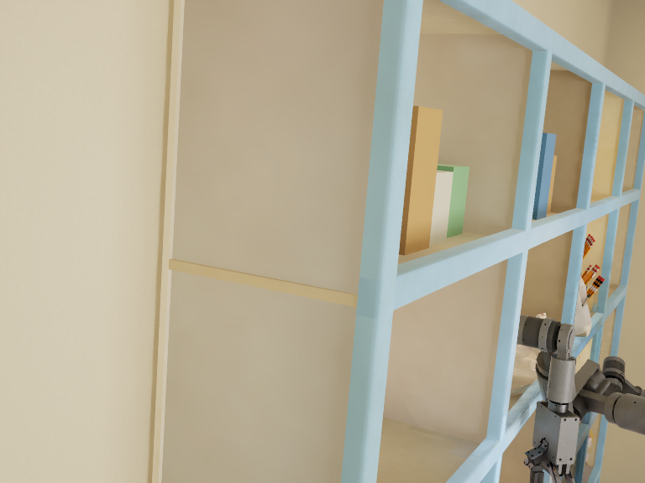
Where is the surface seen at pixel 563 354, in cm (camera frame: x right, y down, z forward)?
(45.7, 21.4, 142.7)

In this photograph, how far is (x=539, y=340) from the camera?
1434mm

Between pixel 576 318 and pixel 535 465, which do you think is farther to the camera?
pixel 576 318

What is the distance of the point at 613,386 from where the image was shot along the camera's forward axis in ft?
6.82

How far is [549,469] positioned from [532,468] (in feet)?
0.24

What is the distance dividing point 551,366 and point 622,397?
0.22m

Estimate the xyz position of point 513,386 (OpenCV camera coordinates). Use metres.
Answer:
(0.414, 0.316, 1.629)

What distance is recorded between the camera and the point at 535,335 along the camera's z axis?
1441 millimetres

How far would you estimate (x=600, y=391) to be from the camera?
1640 mm

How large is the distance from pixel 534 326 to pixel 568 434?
211 millimetres

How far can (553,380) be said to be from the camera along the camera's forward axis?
4.712 feet

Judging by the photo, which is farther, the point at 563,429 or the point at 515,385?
the point at 515,385

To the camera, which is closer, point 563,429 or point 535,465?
point 563,429

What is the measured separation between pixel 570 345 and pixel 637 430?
250 millimetres

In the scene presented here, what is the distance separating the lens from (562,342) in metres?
1.42

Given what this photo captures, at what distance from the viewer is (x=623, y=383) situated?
2112 mm

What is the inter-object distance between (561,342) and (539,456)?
23.0 centimetres

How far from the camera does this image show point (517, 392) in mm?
1651

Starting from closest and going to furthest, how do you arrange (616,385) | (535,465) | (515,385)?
(535,465)
(515,385)
(616,385)

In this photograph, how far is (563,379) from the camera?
1.43 metres

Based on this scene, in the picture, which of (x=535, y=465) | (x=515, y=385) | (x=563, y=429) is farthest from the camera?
(x=515, y=385)

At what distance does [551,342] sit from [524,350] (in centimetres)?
35.7

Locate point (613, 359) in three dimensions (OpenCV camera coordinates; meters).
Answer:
(0.827, 0.335, 2.136)
